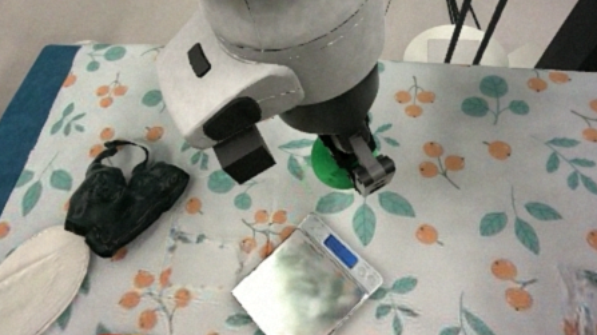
the silver digital scale at pixel column 309, row 268, width
[a] 12 cm [b] 18 cm [c] 8 cm
a
What depth does the camera see the silver digital scale at pixel column 309, row 268 at?
[a] 39 cm [b] 26 cm [c] 58 cm
a
